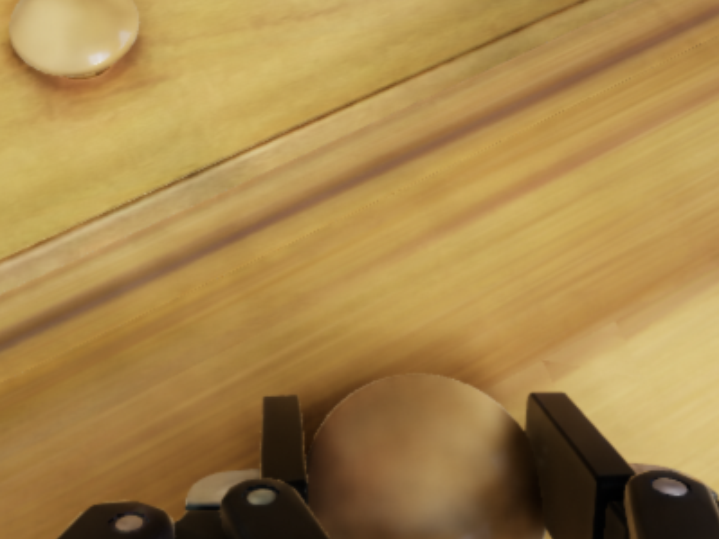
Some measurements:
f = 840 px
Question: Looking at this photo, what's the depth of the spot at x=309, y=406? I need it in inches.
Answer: 7.2

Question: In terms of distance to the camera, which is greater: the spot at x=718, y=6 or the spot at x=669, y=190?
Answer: spot at x=718, y=6

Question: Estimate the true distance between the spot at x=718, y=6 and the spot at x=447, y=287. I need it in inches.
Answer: 5.0

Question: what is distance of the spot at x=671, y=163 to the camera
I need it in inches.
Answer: 8.7

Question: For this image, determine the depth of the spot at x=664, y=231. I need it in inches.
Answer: 8.3

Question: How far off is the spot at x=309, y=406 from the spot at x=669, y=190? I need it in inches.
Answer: 4.2

